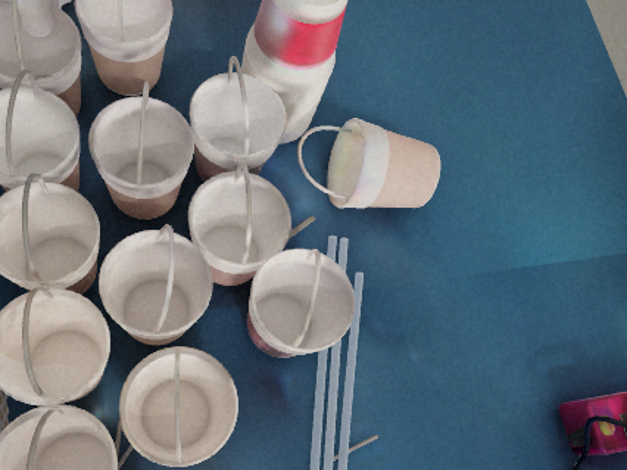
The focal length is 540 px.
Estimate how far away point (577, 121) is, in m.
0.568
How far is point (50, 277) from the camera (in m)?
0.420
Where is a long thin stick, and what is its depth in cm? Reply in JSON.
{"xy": [346, 417], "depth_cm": 42.6}
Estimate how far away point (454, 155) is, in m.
0.527
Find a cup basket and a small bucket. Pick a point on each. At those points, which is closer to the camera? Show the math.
Cup basket: pixel (356, 156), depth ≈ 49.3 cm
Small bucket: pixel (295, 283), depth ≈ 43.1 cm
Comparison: 43.1 < 49.3
Closer: small bucket
